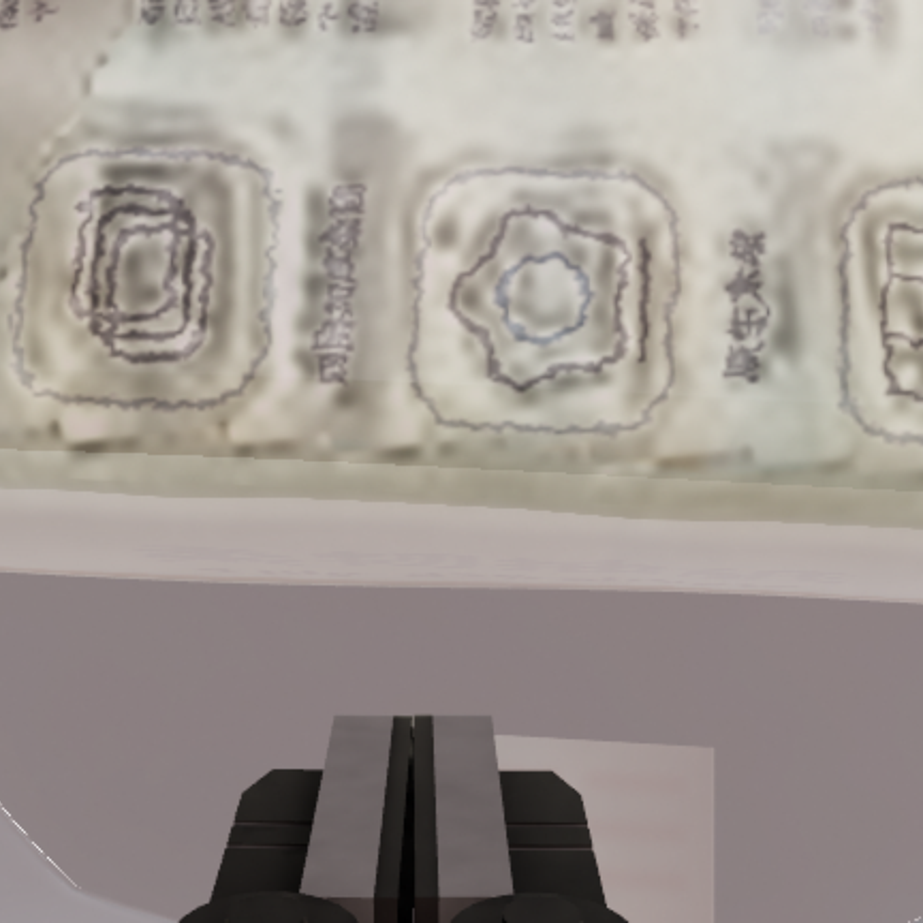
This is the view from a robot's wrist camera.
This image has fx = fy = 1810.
Measured from the fingertips, pixel <840, 276> is 0.110 m away.
Along where the gripper points, the separation between its tips and pixel <280, 334> is 0.090 m.
To be in line with pixel <646, 300>, the fingertips should slide 0.029 m right.
The axial distance from the jaws to pixel <646, 300> is 0.089 m.
The gripper's vertical error to pixel <646, 300>, expressed in its own frame, is 0.034 m up.
To line the gripper up with pixel <280, 334>, it needs to move 0.018 m left.
